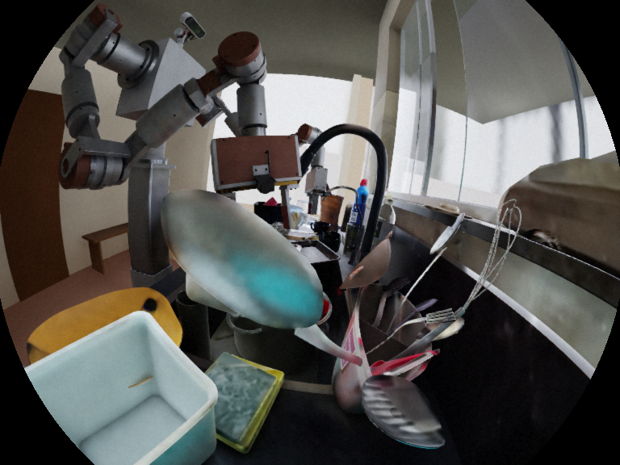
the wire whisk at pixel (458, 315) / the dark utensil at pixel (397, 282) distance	15 centimetres
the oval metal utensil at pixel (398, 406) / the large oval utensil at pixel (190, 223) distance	17 centimetres
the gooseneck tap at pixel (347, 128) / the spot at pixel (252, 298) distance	46 centimetres
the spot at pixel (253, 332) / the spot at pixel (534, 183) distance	44 centimetres
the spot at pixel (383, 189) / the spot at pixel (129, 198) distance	81 centimetres
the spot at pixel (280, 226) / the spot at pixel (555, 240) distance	85 centimetres
